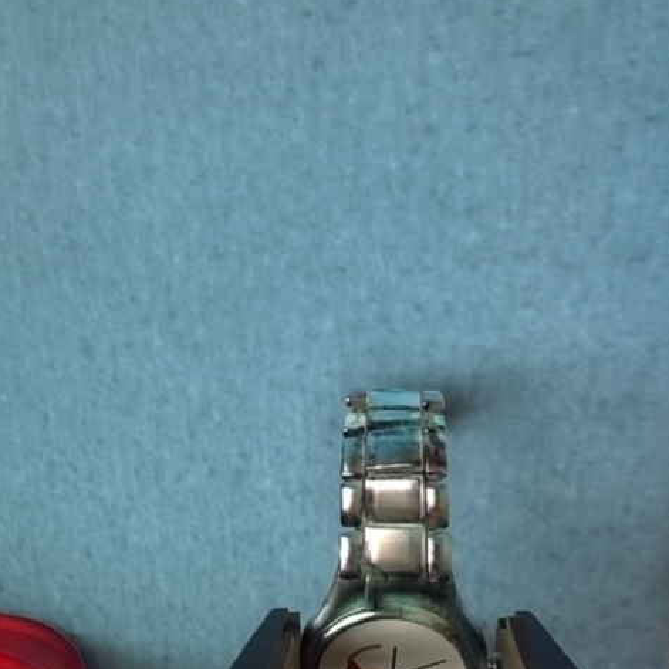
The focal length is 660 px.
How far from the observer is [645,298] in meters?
0.13

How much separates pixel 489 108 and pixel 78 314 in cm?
9.2

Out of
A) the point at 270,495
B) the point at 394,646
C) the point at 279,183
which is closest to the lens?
the point at 394,646

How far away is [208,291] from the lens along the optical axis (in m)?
0.14

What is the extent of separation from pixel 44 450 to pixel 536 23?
134 millimetres

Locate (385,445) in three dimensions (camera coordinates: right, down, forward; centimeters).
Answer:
(0.8, 1.8, 10.8)

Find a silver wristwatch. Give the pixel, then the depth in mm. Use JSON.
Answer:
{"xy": [402, 601], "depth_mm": 103}

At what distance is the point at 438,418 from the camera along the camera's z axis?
11.2cm

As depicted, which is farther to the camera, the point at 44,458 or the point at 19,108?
the point at 44,458

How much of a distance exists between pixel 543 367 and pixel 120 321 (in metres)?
0.09

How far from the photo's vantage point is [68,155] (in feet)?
0.42

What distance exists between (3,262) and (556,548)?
0.14 meters

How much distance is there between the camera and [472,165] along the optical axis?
0.12m

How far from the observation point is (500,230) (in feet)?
0.41

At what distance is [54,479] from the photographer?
155mm

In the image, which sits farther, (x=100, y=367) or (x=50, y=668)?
(x=50, y=668)

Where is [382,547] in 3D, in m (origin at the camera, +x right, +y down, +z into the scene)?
(0.008, 0.032, 0.103)

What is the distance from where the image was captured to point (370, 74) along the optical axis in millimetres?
117
